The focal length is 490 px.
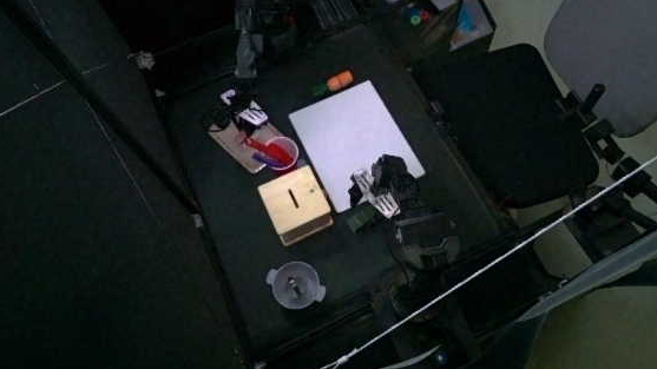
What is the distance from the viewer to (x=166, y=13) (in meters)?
1.53

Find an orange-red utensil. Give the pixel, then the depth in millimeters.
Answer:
[276, 150], 1363 millimeters

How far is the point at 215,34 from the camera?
64.65 inches

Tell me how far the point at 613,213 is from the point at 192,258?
989 millimetres

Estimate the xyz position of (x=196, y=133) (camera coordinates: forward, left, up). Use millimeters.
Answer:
(1506, 403, 155)

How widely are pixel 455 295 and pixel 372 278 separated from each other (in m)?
0.21

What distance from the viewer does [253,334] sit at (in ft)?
4.09

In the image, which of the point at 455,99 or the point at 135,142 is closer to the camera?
the point at 135,142

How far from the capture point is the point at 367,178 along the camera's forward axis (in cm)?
122.9

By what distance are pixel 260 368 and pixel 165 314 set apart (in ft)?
1.65

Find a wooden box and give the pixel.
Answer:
(287, 212)

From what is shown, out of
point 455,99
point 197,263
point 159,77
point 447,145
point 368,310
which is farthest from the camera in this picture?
point 455,99

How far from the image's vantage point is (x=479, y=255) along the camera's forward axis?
1265 mm

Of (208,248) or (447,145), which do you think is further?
(447,145)

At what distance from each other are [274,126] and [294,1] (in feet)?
1.58

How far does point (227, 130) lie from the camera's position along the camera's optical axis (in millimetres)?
1497

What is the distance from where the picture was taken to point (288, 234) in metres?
1.28

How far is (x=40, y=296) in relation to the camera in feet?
1.47

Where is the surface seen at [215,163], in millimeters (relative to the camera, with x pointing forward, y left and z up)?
(1458, 335, 63)
